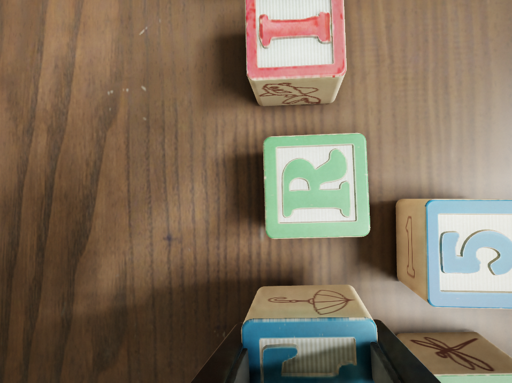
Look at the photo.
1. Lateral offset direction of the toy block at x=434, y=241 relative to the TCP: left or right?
Hmm, right.
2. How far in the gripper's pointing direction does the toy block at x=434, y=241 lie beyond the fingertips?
Approximately 15 millimetres.
